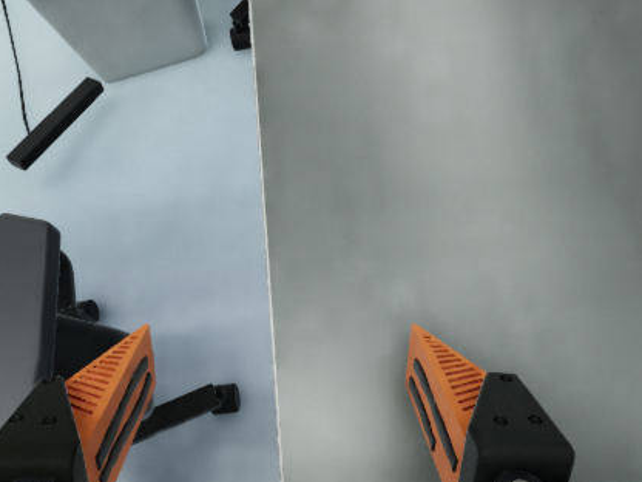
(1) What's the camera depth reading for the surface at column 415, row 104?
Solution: Roughly 246 mm
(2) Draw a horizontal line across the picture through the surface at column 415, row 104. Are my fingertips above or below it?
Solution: Below
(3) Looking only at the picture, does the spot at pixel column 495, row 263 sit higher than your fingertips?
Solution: Yes
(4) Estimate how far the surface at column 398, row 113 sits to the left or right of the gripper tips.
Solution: 54 mm right
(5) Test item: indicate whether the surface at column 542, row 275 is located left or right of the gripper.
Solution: Right
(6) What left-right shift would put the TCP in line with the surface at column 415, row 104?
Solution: 62 mm right
